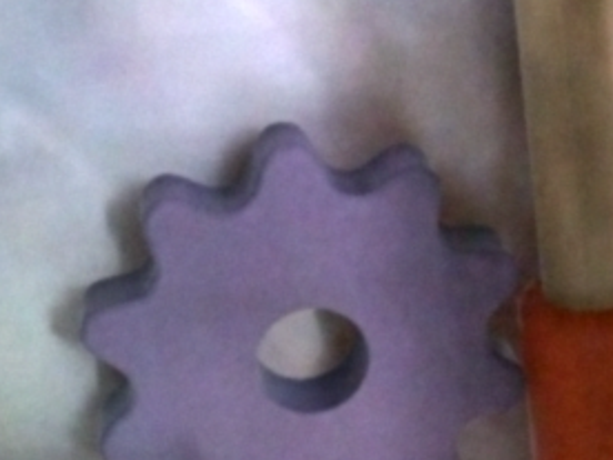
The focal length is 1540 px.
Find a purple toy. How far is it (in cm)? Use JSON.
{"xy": [405, 267], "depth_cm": 17.7}
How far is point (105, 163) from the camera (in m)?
0.175
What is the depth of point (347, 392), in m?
0.182
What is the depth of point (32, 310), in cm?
17.9
